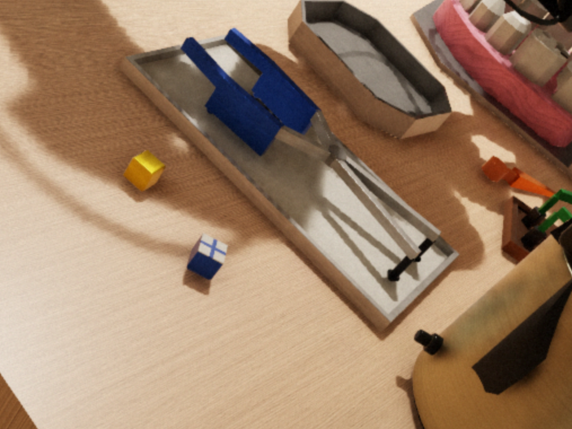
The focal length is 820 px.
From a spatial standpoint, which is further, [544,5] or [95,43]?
[544,5]

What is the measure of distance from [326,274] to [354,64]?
24.5 cm

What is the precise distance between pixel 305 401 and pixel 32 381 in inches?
4.85

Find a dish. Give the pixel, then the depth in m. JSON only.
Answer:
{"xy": [349, 59], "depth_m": 0.627}

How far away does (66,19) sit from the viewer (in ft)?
1.53

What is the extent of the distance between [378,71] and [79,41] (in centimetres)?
26.1

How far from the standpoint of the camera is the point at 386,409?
0.39m

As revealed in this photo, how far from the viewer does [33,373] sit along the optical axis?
0.968ft

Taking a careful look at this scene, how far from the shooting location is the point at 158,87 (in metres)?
0.45

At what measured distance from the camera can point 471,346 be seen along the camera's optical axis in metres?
0.38

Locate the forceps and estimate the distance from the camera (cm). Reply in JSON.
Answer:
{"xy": [258, 119], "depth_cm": 45.4}

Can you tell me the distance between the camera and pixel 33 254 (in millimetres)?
333

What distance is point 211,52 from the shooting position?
52.0 cm

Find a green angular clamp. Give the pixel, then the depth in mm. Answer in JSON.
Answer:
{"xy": [531, 217], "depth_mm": 582}

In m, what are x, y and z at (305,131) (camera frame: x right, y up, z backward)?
(0.011, 0.049, -0.497)

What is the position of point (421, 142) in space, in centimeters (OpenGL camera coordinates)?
(9.7, 5.2, -60.5)

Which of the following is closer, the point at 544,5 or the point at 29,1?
the point at 29,1

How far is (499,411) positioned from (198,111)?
9.00 inches

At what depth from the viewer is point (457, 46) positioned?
742mm
